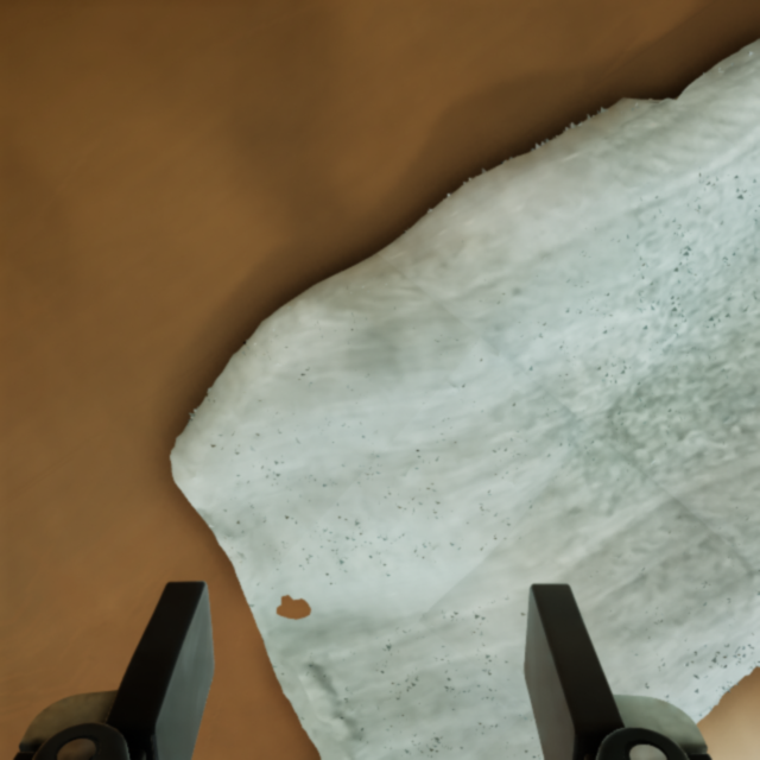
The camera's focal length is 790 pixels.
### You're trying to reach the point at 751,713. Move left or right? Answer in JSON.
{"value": "right"}

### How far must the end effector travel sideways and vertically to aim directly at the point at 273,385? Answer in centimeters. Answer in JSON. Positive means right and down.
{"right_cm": -2.4, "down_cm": -2.7}

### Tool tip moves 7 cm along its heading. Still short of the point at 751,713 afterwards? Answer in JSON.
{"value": false}

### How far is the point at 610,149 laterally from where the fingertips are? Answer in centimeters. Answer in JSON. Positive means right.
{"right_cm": 5.3}

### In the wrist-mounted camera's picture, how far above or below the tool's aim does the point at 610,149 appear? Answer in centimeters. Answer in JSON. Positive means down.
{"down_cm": -8.2}

